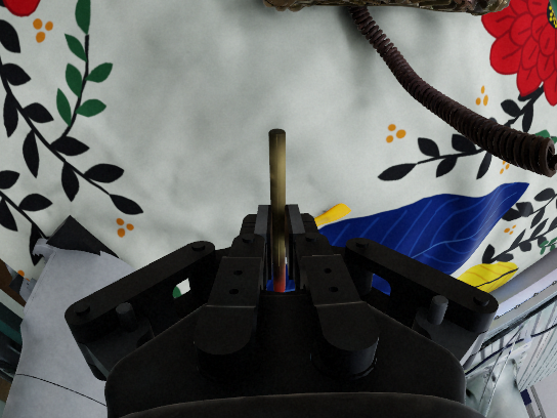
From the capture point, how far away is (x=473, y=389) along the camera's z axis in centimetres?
46.7

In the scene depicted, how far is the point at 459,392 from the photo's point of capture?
49 millimetres

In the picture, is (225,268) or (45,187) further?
(45,187)

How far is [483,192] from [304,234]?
25.9 centimetres

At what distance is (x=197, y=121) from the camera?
23.4 centimetres

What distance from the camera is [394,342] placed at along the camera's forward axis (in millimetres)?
65

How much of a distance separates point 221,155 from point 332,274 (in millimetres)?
193

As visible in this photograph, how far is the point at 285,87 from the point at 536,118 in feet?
0.88

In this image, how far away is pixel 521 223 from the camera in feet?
1.09

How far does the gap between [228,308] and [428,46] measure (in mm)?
233

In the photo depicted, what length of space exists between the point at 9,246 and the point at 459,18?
1.552ft

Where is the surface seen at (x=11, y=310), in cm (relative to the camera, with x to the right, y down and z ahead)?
(-58.5, 22.4, 47.8)

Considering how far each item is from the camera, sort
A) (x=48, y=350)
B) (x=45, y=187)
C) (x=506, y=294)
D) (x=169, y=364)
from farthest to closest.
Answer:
1. (x=506, y=294)
2. (x=45, y=187)
3. (x=48, y=350)
4. (x=169, y=364)

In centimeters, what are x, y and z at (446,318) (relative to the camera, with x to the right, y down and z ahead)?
(4.9, 3.2, 7.8)

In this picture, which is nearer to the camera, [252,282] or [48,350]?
[252,282]

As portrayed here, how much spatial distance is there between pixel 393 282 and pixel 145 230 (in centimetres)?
26.7

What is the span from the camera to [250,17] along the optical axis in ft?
0.62

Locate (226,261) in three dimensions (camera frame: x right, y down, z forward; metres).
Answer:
(-0.015, 0.016, 0.091)

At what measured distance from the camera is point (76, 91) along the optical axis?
0.672 feet

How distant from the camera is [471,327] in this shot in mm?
72

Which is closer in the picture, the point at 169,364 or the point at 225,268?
the point at 169,364

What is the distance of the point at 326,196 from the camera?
0.938 feet

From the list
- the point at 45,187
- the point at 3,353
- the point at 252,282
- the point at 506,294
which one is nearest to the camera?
the point at 252,282
